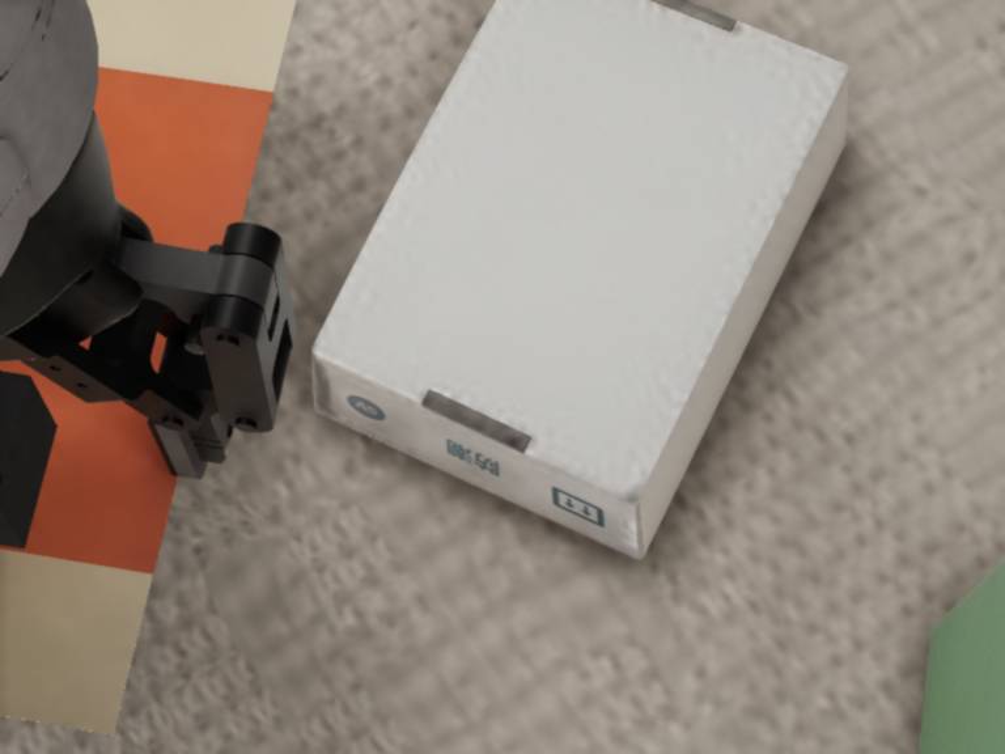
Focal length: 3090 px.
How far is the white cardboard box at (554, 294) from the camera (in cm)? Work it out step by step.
True size ≈ 13.6 cm
Endpoints: (464, 480), (696, 4)
Size in the image = √((696 − 464)² + (480 − 4)²) = 530 px
Distance = focal length × true size / size in the image = 3090 × 13.6 / 530 = 79.3 cm
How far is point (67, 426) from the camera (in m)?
0.739
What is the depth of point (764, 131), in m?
0.778
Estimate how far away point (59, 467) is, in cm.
73.5
